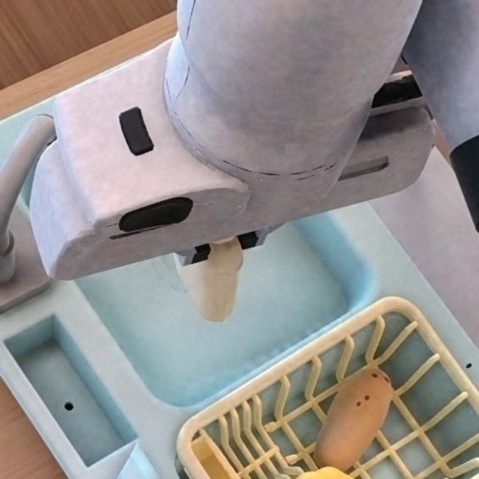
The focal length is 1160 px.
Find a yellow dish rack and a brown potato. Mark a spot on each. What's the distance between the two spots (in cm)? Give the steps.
Yellow dish rack: pixel (214, 470), depth ~ 73.0 cm
Brown potato: pixel (348, 416), depth ~ 74.1 cm
Difference in the image plane ~ 9.0 cm
Depth difference = 74.1 - 73.0 = 1.1 cm
Straight-line distance = sqrt(difference in the image plane**2 + depth difference**2) = sqrt(9.0**2 + 1.1**2) = 9.1 cm
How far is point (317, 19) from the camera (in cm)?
38.3
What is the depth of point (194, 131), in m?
0.471
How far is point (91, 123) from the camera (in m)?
0.493
